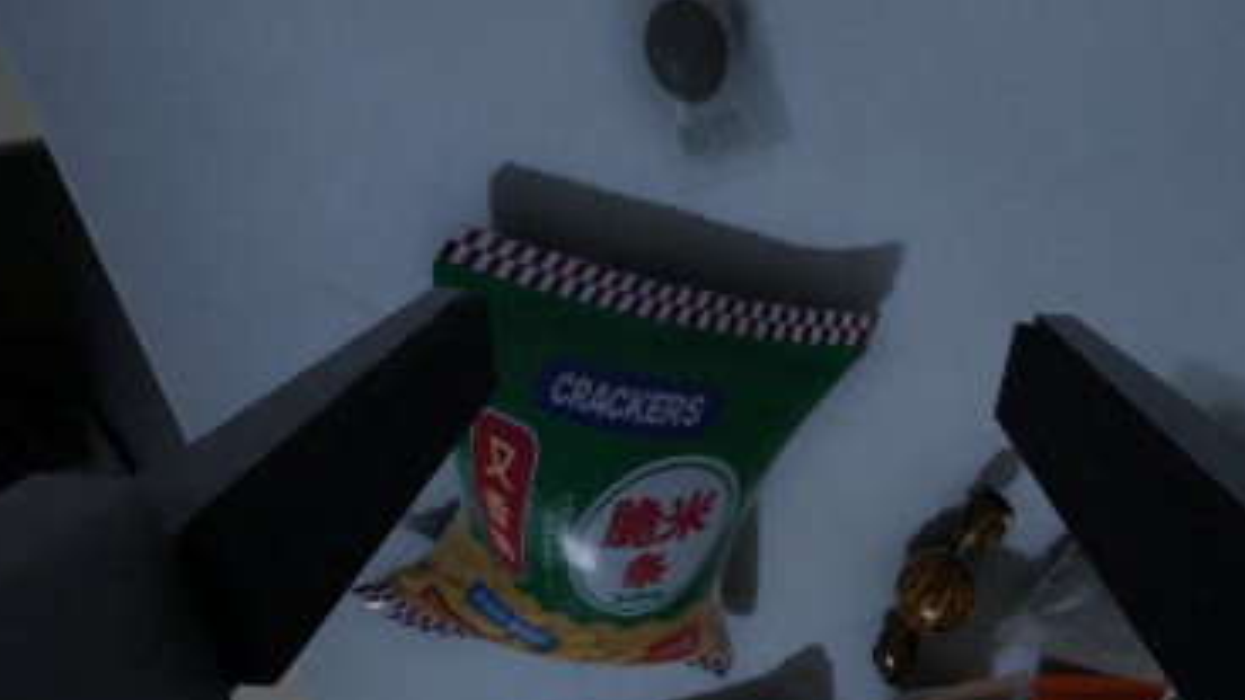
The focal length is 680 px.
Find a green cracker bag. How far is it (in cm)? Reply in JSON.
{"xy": [593, 414], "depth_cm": 14.9}
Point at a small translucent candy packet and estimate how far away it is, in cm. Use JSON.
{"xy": [705, 76], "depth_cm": 13.6}
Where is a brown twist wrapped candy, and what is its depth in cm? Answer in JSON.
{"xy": [935, 573], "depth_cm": 20.1}
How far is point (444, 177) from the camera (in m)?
0.157
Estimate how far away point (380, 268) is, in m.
0.167
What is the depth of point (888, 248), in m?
0.171
